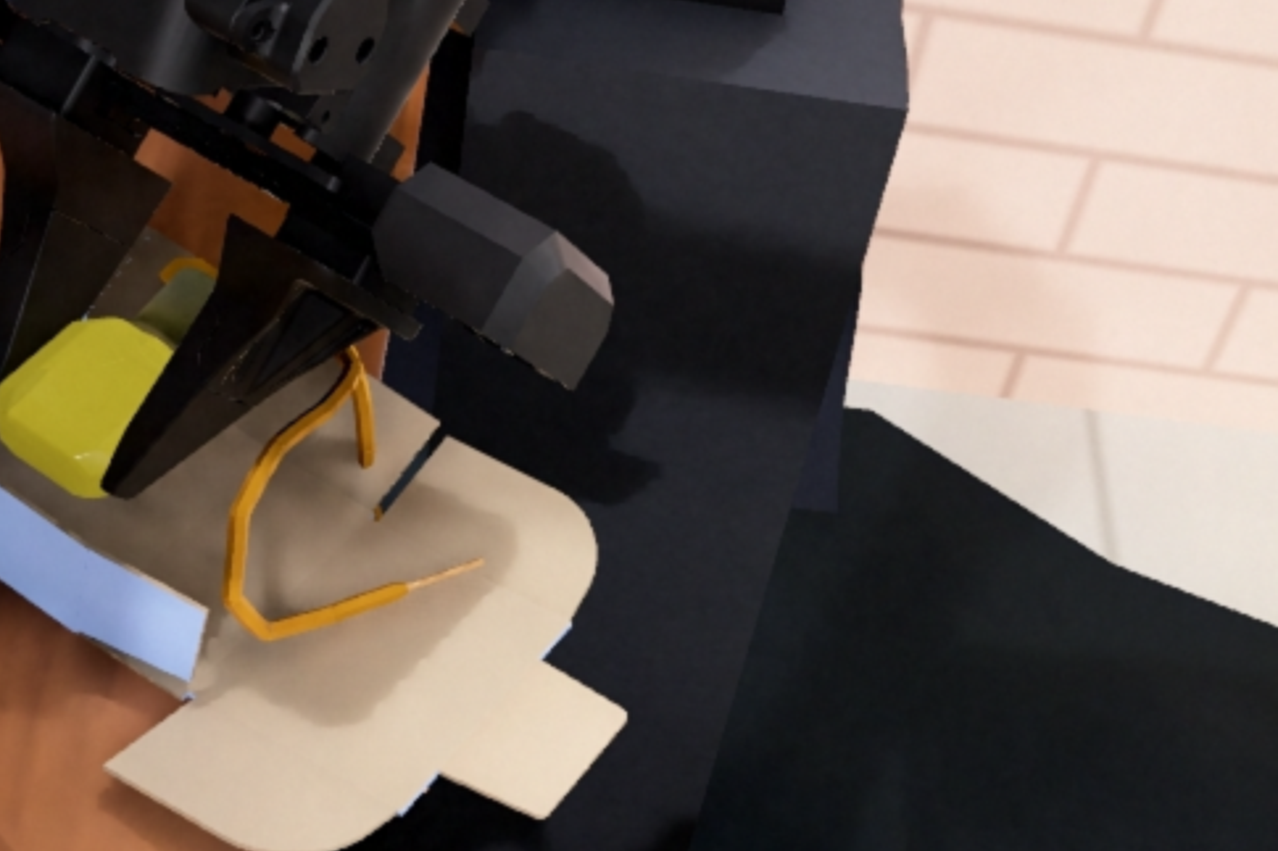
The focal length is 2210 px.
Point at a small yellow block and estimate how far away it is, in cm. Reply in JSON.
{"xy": [69, 443], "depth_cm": 50.1}
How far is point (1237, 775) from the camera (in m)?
1.183
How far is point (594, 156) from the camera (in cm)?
72.3
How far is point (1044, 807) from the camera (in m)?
1.154
